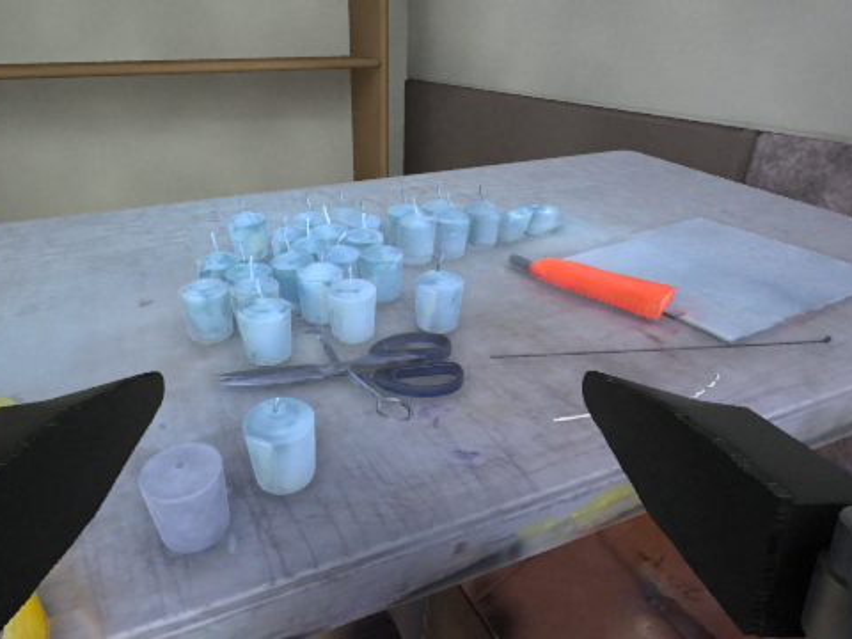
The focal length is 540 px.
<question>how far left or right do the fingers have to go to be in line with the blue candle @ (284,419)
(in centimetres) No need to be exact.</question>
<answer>5 centimetres to the left or so.</answer>
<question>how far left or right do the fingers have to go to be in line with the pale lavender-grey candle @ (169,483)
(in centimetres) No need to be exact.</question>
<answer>9 centimetres to the left or so.</answer>
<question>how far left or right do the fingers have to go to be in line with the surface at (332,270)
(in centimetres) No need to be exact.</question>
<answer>3 centimetres to the left or so.</answer>
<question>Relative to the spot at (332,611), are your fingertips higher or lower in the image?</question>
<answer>In the image, the fingertips appear higher than the spot at (332,611).</answer>
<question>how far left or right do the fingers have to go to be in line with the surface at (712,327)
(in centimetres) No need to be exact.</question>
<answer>27 centimetres to the right or so.</answer>
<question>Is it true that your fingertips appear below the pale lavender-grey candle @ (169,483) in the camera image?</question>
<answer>No.</answer>
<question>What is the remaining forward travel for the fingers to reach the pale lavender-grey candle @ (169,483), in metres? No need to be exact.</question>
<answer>0.09 metres from the fingertips.</answer>
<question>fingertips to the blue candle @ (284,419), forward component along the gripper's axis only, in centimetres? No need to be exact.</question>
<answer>13 centimetres ahead.</answer>
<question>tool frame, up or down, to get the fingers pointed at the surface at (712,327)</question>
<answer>The gripper should go down.</answer>
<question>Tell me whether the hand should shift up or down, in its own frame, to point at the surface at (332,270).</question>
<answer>Go down.</answer>
